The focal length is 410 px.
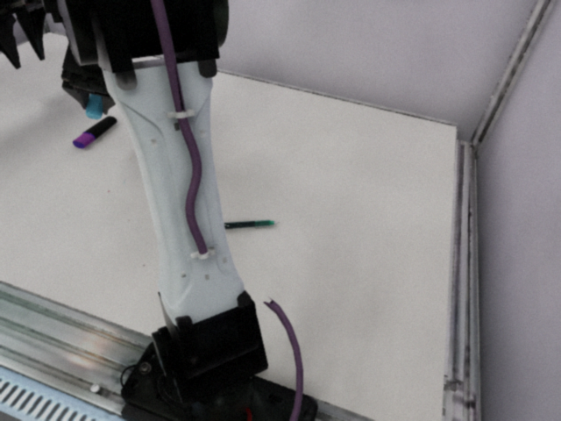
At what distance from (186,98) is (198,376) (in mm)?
246

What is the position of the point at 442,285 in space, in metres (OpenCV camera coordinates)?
(0.234, 0.109, 0.601)

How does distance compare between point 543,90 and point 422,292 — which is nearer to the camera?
point 422,292

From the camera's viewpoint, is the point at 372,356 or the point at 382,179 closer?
the point at 372,356

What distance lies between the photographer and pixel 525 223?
0.588 metres

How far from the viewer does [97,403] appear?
444 millimetres

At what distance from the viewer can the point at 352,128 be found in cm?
89.9

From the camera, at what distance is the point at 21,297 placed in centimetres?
53.1

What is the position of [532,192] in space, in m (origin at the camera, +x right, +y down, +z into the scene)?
(0.361, -0.026, 0.595)

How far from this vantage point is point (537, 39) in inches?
30.97

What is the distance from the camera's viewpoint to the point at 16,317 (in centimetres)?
51.0

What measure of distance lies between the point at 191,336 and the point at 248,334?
0.052m

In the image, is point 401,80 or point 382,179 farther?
point 401,80

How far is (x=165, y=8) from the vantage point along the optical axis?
0.782 ft

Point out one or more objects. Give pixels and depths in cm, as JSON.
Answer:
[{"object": "black highlighter", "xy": [111, 121], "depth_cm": 82.4}, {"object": "green pen", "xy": [269, 223], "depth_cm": 65.6}]

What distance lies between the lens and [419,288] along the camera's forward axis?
1.946 feet

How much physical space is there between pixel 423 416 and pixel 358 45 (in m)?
0.764

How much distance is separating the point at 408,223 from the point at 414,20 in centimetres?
45.6
